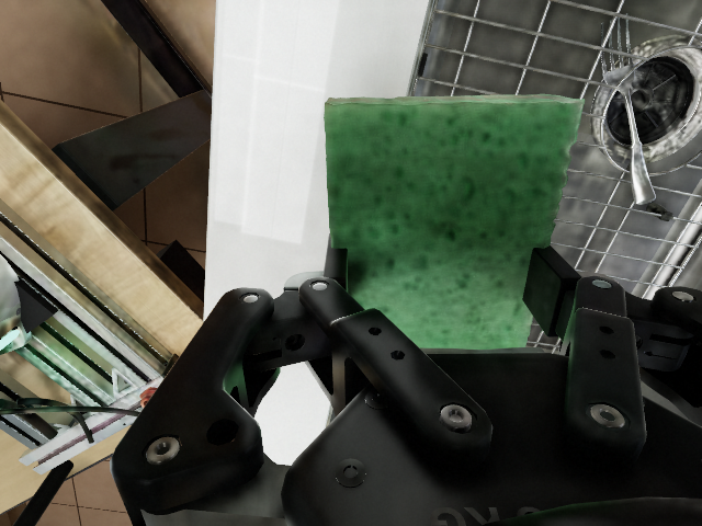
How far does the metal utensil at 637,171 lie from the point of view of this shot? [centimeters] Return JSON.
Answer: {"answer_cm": 42.9}
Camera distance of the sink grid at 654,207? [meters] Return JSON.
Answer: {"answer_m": 0.466}
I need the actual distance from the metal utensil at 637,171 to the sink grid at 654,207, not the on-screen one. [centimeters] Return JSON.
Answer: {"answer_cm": 6.5}
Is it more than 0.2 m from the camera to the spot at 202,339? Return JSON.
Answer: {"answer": false}
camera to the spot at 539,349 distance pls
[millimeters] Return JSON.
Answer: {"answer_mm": 99}
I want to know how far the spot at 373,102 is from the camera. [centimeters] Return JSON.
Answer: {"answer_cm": 12.8}
